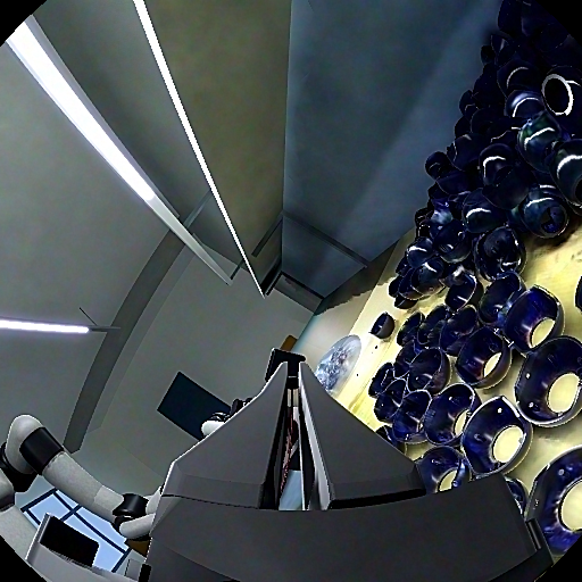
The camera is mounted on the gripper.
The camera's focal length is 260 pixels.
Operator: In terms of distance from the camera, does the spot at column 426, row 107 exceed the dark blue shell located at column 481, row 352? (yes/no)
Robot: Yes
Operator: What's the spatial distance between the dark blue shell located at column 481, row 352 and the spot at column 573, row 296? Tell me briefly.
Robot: About 4.8 inches.
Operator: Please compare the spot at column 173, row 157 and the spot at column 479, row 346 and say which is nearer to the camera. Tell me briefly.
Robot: I'd say the spot at column 479, row 346.
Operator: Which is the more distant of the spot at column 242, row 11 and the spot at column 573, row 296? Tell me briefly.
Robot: That would be the spot at column 242, row 11.
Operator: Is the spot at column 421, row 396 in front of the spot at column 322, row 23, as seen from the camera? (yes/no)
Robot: Yes
